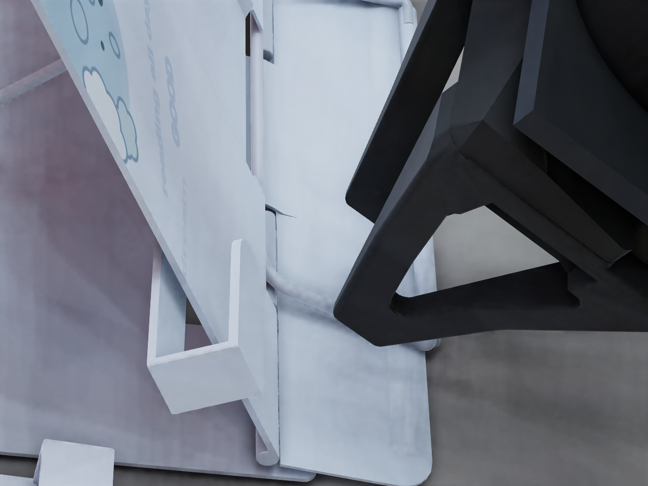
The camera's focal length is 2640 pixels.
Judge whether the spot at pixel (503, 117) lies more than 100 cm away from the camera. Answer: no
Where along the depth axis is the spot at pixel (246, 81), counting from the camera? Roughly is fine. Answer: 67 cm
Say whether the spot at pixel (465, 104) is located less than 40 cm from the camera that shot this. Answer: no
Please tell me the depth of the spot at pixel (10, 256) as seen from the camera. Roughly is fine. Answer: 62 cm
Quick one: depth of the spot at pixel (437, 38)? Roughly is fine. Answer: 58 cm
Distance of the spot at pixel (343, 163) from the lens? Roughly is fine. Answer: 66 cm
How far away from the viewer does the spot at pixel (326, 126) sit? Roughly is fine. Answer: 67 cm
